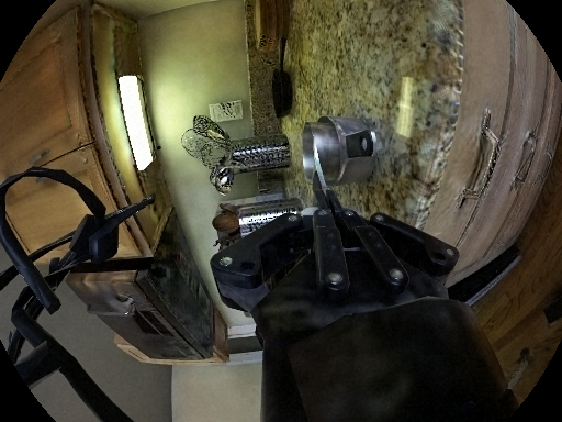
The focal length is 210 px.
Q: Estimate the camera's range to the turner at column 199, row 121.
a: 0.308 metres
b: 0.164 metres
c: 0.087 metres
d: 0.578 metres
A: d
Q: Work out which of the point at column 311, row 88 and the silver measuring cup at column 327, row 169 is closer to the camera.
a: the silver measuring cup at column 327, row 169
b: the point at column 311, row 88
A: a
Q: Not the pixel distance, the real one: how far is the silver measuring cup at column 327, row 169 from the turner at column 199, row 121?
a: 1.965 metres
b: 1.018 metres
c: 3.795 metres
d: 0.527 metres
A: d
Q: Is it more than 0.2 metres from the camera to the drawer at column 508, row 242?
a: No
b: Yes
A: b
